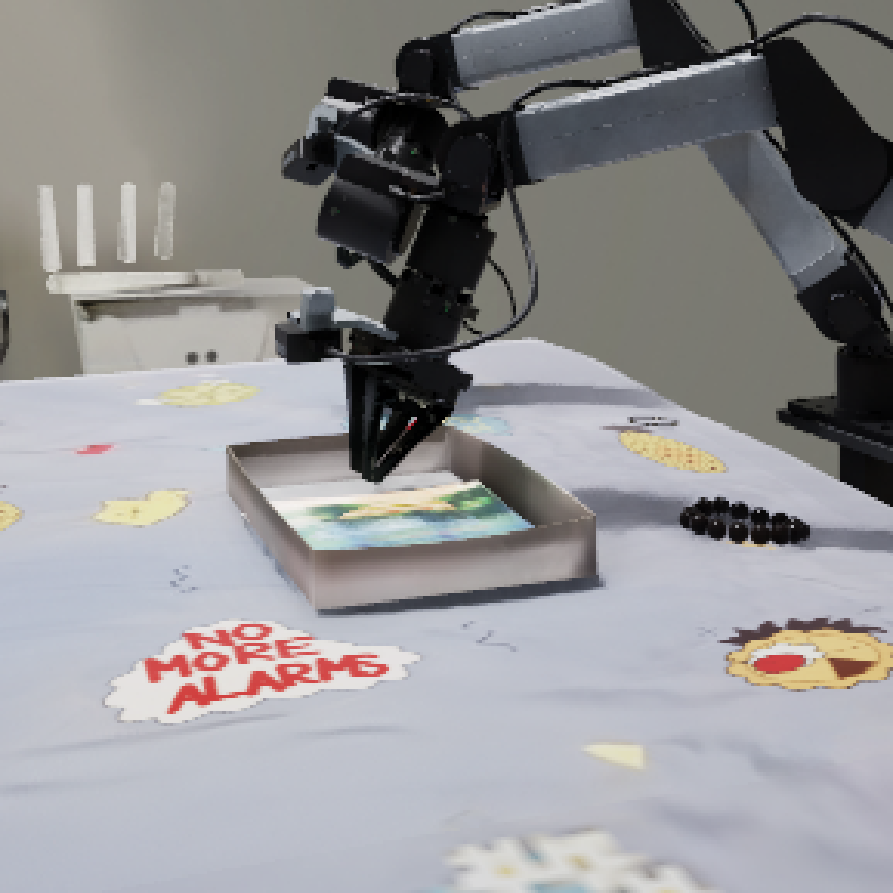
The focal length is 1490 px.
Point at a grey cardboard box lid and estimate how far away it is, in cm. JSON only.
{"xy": [282, 461], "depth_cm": 117.8}
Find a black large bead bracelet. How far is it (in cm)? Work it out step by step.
Pixel: (706, 526)
Edges: (679, 513), (809, 532)
Apparent size = √((809 − 679)² + (532 − 513)²) = 131 px
Actual size ≈ 8.7 cm
Depth = focal length × actual size / apparent size = 1490 × 8.7 / 131 = 99.0 cm
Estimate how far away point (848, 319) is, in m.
1.35
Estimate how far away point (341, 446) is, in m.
1.19
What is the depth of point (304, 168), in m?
1.42
